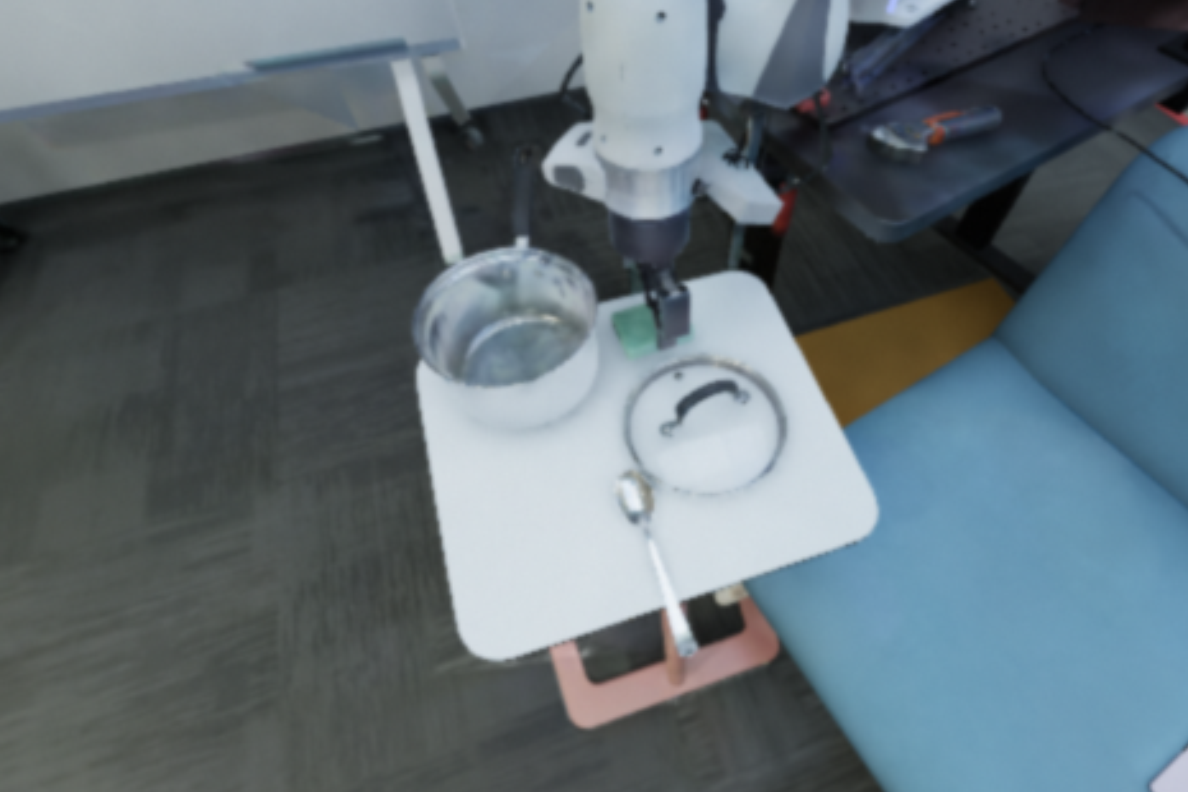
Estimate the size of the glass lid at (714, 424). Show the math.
True size ~ 16.5 cm
Edge pixels: (623, 424), (786, 424)
Size in the image = 786 - 623 = 163 px
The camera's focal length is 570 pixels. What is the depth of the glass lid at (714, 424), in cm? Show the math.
Distance from the camera = focal length * true size / size in the image = 570 * 16.5 / 163 = 57.7 cm
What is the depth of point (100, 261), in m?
1.595
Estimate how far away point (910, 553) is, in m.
0.693
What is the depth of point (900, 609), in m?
0.660
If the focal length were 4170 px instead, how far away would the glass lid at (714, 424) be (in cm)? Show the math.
Distance from the camera = focal length * true size / size in the image = 4170 * 16.5 / 163 = 422.1 cm
